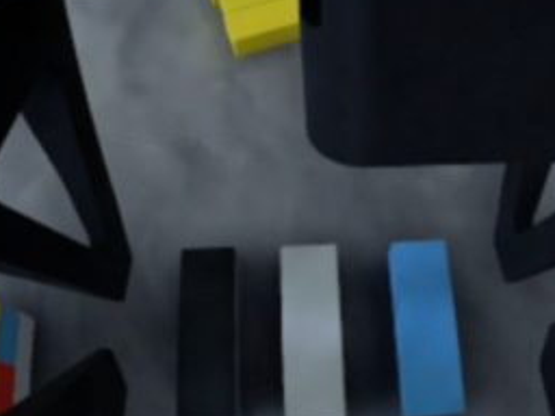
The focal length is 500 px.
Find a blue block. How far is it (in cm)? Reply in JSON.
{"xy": [426, 269], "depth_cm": 14.2}
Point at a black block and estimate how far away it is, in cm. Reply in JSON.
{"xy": [209, 291], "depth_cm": 14.0}
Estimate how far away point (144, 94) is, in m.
0.18
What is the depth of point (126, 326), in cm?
14.6
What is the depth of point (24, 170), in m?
0.17
